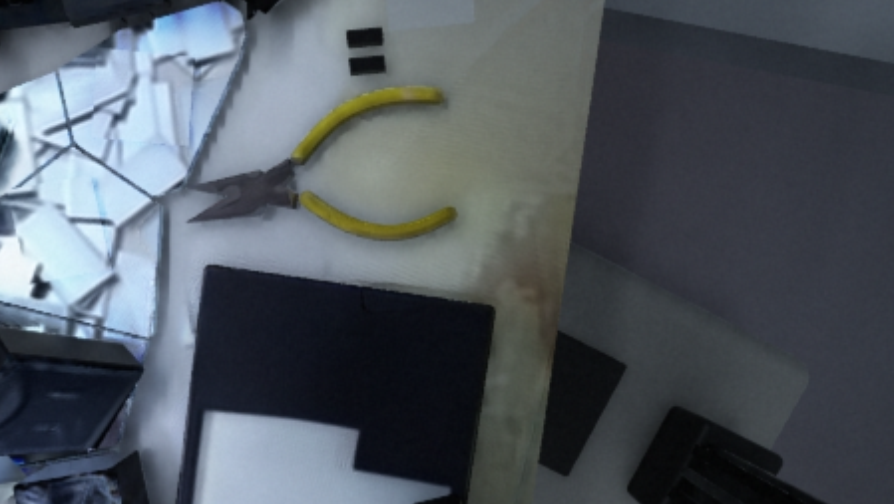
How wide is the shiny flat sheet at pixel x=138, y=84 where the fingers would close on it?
~4.2 cm
